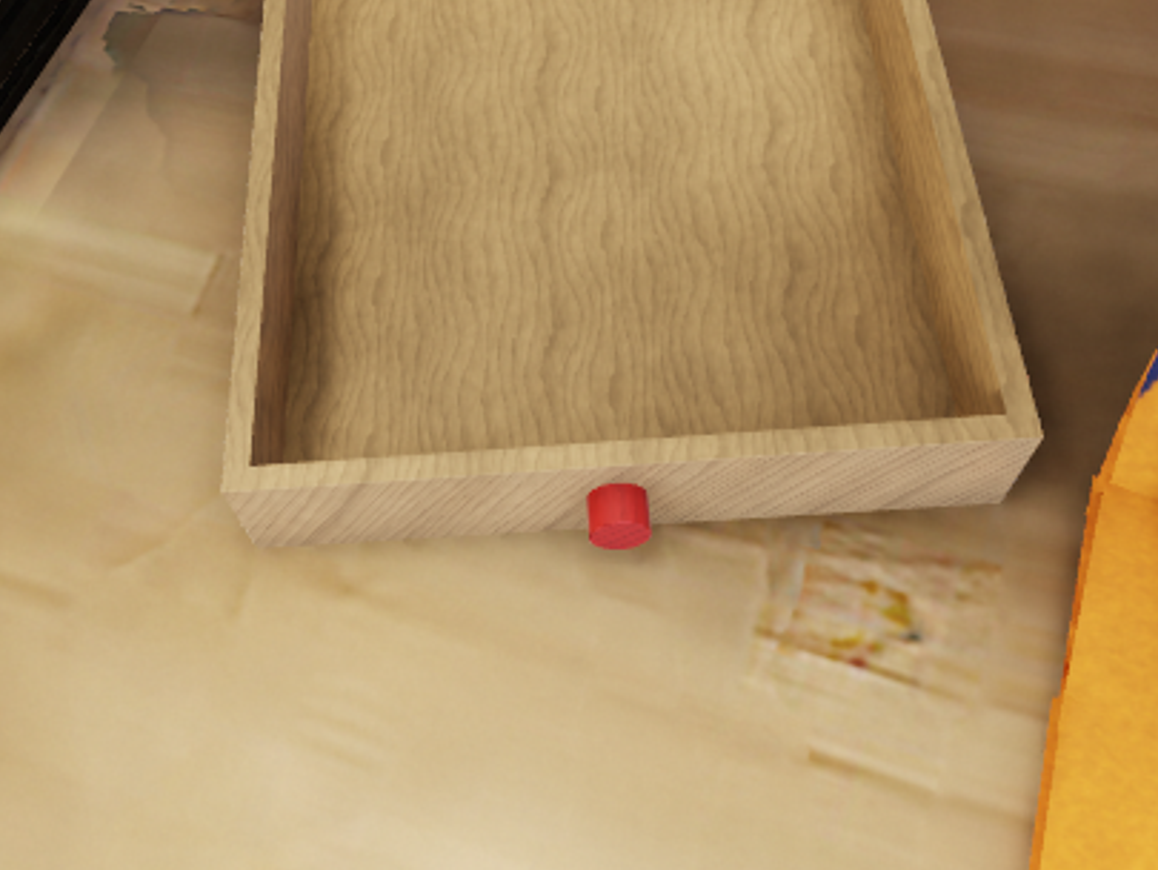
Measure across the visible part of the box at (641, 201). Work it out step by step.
Real size ≈ 23.1 cm
Endpoints: (245, 201), (980, 201)
Apparent size = 980 − 245 = 735 px
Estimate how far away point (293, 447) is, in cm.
37.8
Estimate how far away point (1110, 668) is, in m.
0.310
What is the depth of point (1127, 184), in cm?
38.9
